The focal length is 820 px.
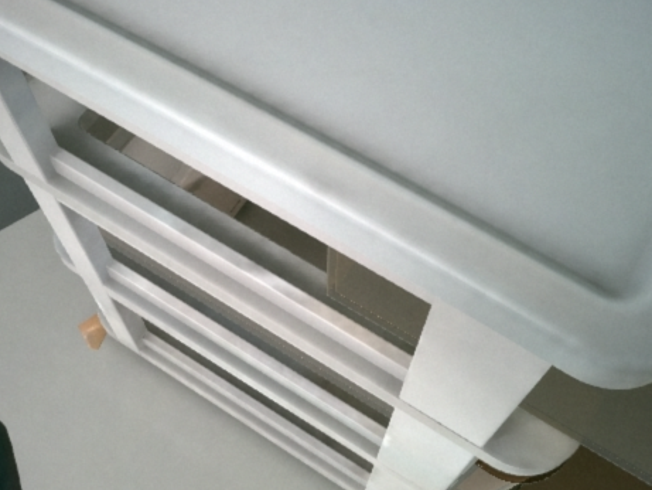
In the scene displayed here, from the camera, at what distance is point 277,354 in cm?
36.2

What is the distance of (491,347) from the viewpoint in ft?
0.63

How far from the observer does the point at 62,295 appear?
0.48 metres

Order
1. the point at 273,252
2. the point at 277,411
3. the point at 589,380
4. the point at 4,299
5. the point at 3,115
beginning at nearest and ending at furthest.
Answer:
the point at 589,380, the point at 3,115, the point at 273,252, the point at 277,411, the point at 4,299

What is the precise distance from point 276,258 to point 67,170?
8.0 centimetres

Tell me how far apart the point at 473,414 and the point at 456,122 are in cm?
8.7

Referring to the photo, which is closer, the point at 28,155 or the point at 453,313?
the point at 453,313

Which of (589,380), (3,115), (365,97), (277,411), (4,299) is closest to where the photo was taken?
(589,380)

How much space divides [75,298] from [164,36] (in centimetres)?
30.5

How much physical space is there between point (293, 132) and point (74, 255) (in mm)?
201

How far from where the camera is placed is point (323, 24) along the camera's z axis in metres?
0.21

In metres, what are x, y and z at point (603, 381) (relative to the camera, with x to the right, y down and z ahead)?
(0.059, 0.029, 0.176)

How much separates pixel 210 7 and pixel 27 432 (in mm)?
315

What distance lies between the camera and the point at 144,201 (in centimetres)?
27.8

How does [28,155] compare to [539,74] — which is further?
[28,155]

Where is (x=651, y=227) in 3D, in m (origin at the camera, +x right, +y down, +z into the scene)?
(0.073, -0.004, 0.187)

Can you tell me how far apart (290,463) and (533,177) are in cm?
29.2

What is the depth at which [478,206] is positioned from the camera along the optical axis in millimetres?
187

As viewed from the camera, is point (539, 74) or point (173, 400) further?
point (173, 400)

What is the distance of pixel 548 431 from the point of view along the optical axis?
0.26m

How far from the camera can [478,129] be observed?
0.644ft

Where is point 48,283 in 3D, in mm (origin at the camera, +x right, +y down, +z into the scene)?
(-164, 23, 485)

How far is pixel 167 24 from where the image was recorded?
0.21m
